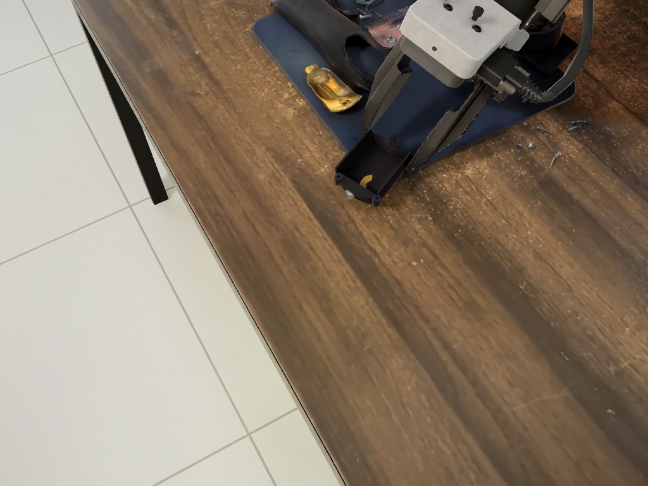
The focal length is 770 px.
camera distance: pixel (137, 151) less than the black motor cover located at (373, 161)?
Nope.
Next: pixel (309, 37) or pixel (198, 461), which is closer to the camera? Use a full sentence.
For pixel (309, 37) versus pixel (198, 461), closer to the camera is pixel (309, 37).
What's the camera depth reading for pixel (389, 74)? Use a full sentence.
From the look of it, pixel (389, 74) is 49.7 centimetres from the camera.
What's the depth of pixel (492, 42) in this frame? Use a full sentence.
Pixel (492, 42) has a depth from the camera of 41.7 centimetres.
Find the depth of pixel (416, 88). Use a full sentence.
The z-distance from the camera to pixel (416, 88) is 59.4 centimetres.
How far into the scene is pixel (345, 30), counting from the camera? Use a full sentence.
In this image, the depth of pixel (345, 30) is roughly 60.8 centimetres.
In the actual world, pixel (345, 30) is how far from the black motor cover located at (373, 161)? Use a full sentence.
In the real scene, pixel (345, 30) and the black motor cover located at (373, 161) are separated by 13.7 centimetres, point to point.
